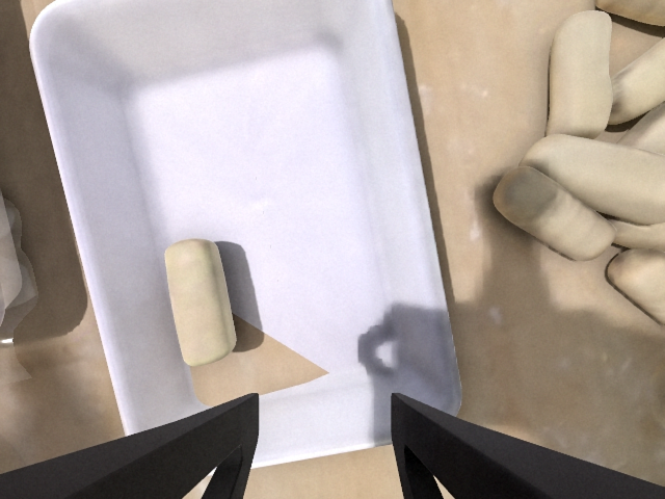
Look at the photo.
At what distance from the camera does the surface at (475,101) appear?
148 millimeters
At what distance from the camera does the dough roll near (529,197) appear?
127 millimeters
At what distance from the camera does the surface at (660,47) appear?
127 millimeters
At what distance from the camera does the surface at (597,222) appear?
128 millimeters
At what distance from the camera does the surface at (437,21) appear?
147 millimeters
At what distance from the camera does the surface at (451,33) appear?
147 millimeters
